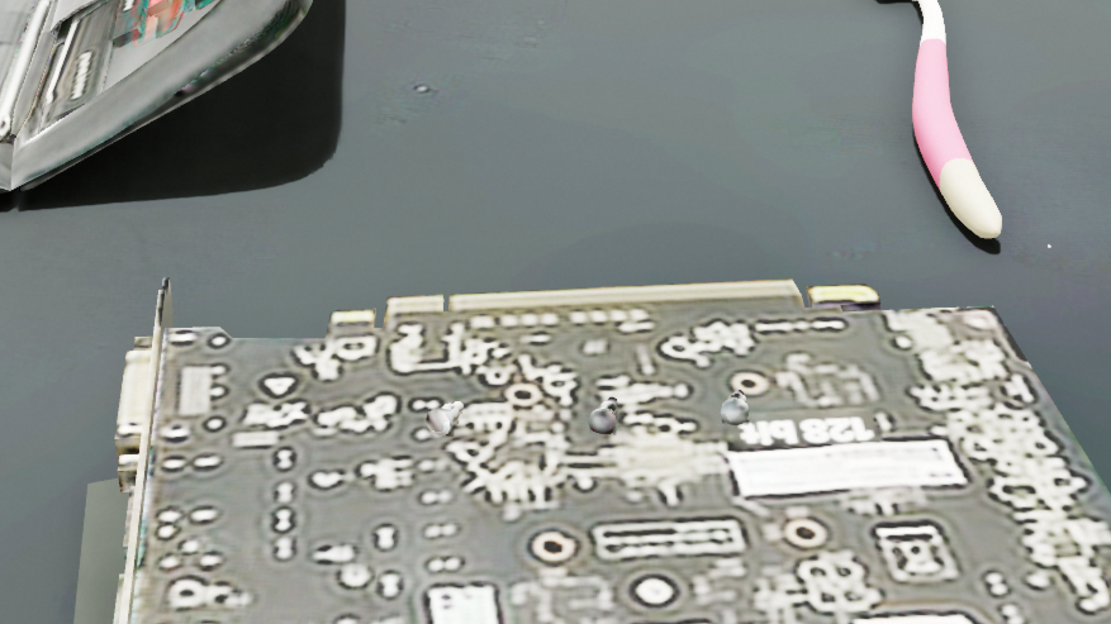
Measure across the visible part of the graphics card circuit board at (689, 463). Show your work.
Actual size ≈ 17.1 cm
Edges: (125, 560), (1052, 401)
Size in the image = √((1052 - 125)² + (560 - 401)²) = 941 px
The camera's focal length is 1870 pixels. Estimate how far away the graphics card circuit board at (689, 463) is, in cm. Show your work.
Distance = focal length · actual size / size in the image = 1870 · 17.1 / 941 = 34.0 cm
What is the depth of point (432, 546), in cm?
31.7
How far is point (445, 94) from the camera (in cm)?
54.2
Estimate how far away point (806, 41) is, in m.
0.567
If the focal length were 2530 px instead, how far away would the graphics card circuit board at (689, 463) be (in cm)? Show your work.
Distance = focal length · actual size / size in the image = 2530 · 17.1 / 941 = 46.0 cm
